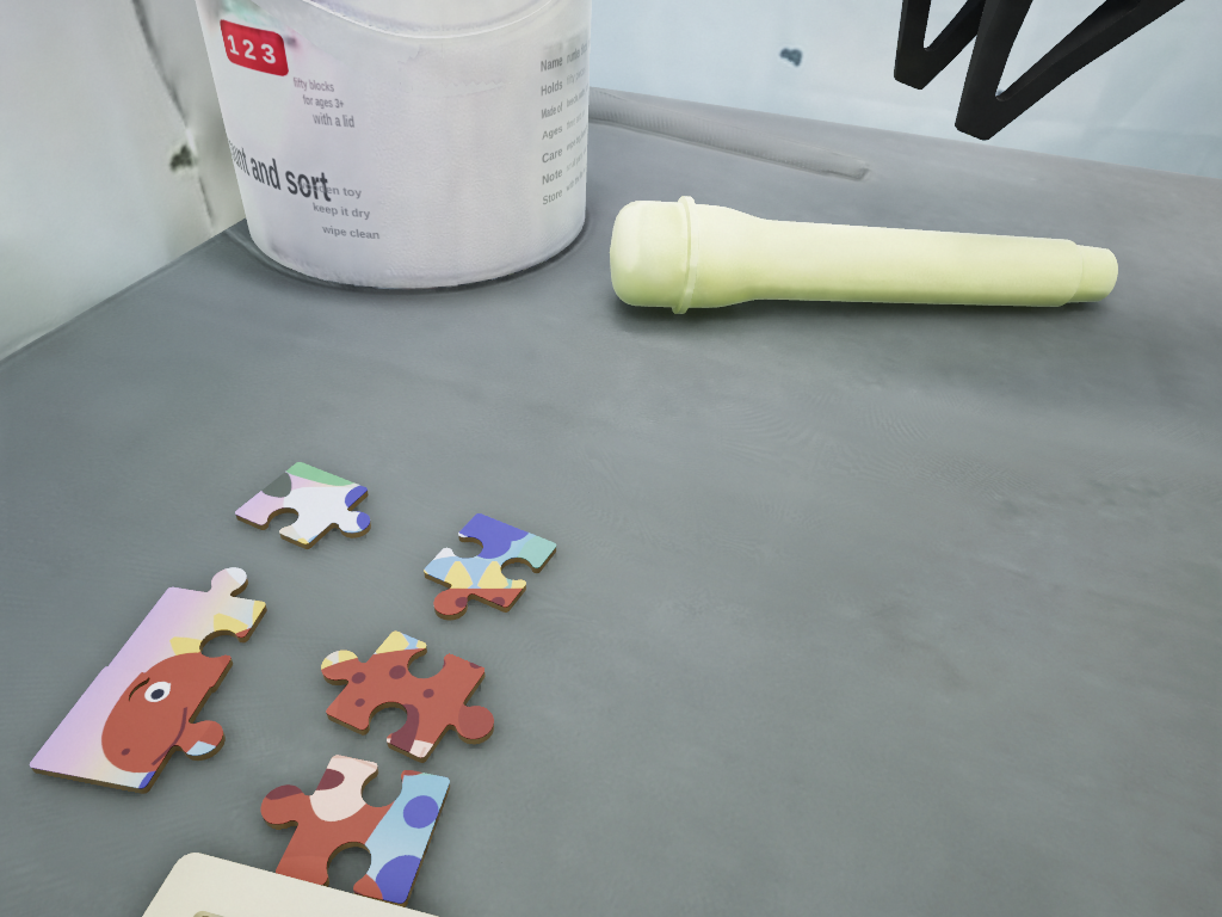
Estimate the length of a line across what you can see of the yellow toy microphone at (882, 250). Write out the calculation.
True size ~ 22.1 cm
Edge pixels: (609, 256), (1090, 247)
Size in pixels = sqrt((1090 - 609)**2 + (256 - 247)**2) = 481 px
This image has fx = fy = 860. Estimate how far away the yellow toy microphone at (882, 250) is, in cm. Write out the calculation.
Distance from the camera = focal length * true size / size in pixels = 860 * 22.1 / 481 = 39.5 cm
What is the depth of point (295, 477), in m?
0.286
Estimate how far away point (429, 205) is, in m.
0.371
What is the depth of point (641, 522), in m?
0.281
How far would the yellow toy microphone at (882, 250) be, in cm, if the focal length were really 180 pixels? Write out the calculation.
Distance from the camera = focal length * true size / size in pixels = 180 * 22.1 / 481 = 8.3 cm
